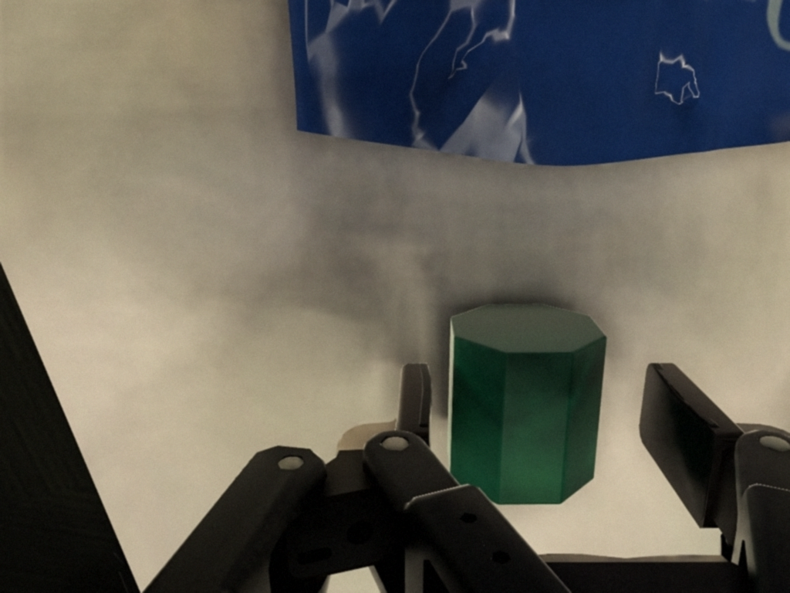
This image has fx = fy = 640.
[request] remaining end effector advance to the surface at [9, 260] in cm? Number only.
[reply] 1.9
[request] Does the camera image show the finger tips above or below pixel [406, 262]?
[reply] below
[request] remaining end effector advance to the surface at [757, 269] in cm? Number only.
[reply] 2.1
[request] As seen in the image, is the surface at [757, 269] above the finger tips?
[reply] yes
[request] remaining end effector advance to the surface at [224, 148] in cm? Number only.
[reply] 2.0
